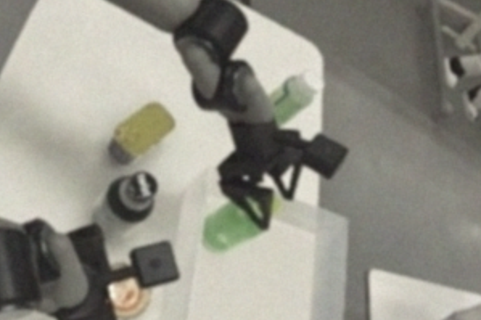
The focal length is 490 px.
Query: how long the gold lidded rectangular can at column 126, row 148 is? Use cm. Tell me briefly.
Result: 11.0 cm or so.
Query: How wide should I open the fingers to get around the gold lidded rectangular can at column 126, row 148? Use cm. Tell me briefly.
Result: Maybe 5.7 cm.
Query: Say how far the black bottle at column 111, row 214 is from the gold lidded rectangular can at column 126, row 148. Use cm. Answer in a sentence.
Result: The distance is about 12.0 cm.
Query: How far away from the viewer does the gold lidded rectangular can at column 126, row 148 sit? Use cm. Tell me briefly.
Result: 67.6 cm or so.
Query: What distance separates the black bottle at column 111, row 214 from the camera? Use cm. Answer in a sentence.
Result: I'd say 60.4 cm.
